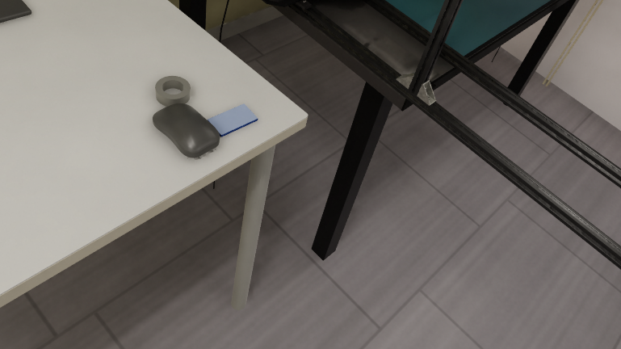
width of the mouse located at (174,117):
5.8 centimetres.
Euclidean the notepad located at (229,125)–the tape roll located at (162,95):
11.0 centimetres.
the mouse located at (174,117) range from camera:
79.1 centimetres.
